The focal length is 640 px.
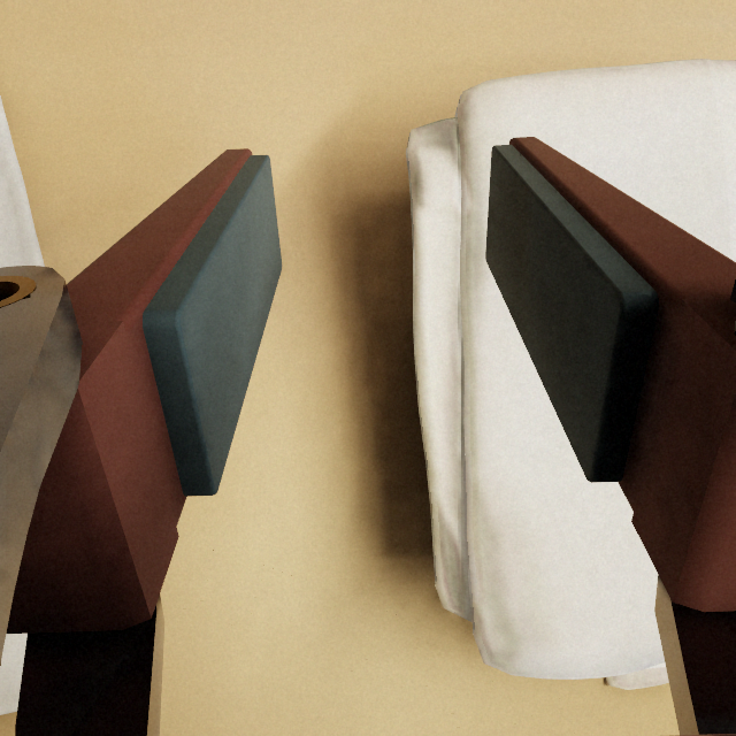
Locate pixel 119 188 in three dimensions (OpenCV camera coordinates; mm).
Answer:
(-76, -55, 194)

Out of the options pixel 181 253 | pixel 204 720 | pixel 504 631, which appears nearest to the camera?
pixel 181 253

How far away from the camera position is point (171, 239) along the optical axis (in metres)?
0.064

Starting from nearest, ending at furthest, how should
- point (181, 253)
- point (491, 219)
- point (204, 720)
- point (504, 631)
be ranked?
point (181, 253)
point (491, 219)
point (504, 631)
point (204, 720)

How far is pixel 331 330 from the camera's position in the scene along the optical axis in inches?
8.22

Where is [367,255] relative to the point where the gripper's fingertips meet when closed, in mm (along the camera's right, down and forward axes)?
(-3, -11, 109)

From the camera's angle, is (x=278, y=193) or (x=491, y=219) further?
(x=278, y=193)

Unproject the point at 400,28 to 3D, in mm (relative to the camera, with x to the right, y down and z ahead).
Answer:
(12, -121, 227)

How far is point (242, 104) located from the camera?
208mm

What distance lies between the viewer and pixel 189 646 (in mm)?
187

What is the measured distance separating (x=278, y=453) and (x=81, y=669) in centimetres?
15.2

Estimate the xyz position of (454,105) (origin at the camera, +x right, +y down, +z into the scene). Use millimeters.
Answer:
(31, -95, 230)

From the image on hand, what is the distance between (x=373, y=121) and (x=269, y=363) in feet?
0.301

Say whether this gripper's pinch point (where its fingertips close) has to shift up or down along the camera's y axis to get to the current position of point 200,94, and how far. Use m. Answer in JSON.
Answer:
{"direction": "up", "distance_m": 0.061}

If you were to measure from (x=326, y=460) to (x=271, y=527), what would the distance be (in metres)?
0.026

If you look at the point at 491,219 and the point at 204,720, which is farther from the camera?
the point at 204,720

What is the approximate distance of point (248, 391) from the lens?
0.199 metres

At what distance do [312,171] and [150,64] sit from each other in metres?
0.059

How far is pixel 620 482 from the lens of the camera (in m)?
0.060

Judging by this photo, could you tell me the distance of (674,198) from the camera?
176 millimetres

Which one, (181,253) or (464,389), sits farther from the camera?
(464,389)

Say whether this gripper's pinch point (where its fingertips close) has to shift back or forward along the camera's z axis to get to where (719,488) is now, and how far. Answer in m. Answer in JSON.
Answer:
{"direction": "back", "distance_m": 0.062}

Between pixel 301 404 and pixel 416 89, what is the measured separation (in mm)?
119

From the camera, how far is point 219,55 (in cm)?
20.7

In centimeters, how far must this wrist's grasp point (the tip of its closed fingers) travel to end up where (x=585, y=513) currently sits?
10.5

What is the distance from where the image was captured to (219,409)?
63 millimetres

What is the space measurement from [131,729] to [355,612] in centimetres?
16.7
